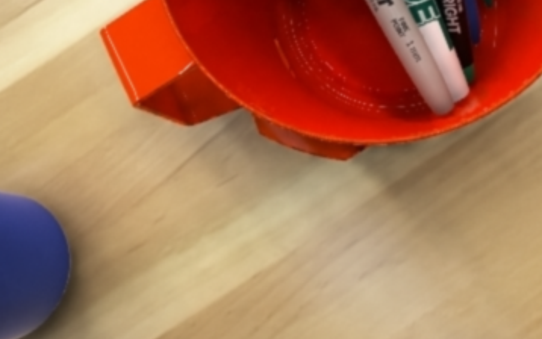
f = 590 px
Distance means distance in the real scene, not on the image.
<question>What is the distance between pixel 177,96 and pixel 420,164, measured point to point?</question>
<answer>3.9 in</answer>
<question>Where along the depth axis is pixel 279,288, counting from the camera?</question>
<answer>9.9 in</answer>
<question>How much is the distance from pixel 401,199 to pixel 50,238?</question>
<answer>5.6 in</answer>
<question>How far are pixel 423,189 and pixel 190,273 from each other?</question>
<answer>4.1 in</answer>
